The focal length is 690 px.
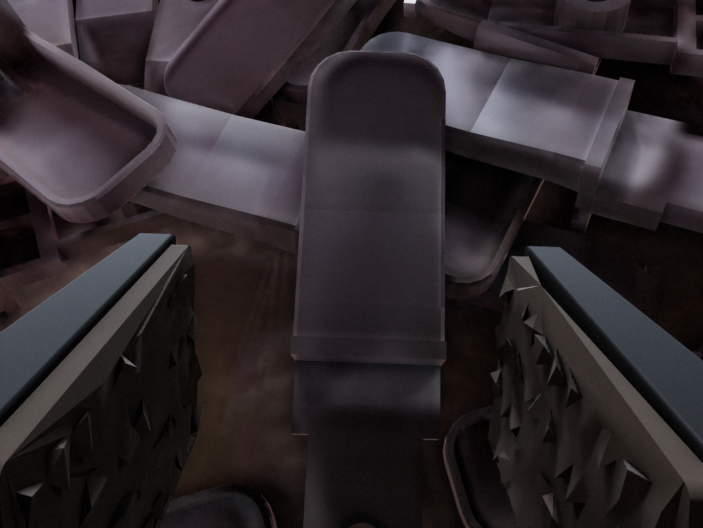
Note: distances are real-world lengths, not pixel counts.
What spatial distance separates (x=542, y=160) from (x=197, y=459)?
71 millimetres

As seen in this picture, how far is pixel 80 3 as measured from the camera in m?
0.141

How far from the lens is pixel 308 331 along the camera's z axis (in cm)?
9.2

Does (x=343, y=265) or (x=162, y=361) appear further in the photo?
(x=343, y=265)

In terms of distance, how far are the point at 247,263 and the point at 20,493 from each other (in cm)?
9.0

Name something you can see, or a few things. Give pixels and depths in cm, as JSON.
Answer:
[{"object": "mauve clip", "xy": [374, 230], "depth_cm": 9.6}]

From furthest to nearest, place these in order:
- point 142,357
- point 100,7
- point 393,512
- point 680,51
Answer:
point 100,7 → point 680,51 → point 393,512 → point 142,357

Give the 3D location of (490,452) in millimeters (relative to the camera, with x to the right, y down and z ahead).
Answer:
(22, 29, 108)

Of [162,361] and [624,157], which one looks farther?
[624,157]

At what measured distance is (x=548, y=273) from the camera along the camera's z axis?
0.071 meters

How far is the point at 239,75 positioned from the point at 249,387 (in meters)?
0.054

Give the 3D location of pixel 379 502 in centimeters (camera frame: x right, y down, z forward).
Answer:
(0.4, 3.1, 9.2)

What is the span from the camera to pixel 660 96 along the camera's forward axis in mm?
138

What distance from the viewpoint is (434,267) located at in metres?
0.094

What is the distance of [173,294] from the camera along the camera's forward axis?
0.229 feet

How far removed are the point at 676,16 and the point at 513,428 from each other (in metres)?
0.084

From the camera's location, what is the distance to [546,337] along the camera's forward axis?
64 millimetres

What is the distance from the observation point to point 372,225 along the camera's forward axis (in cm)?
9.6
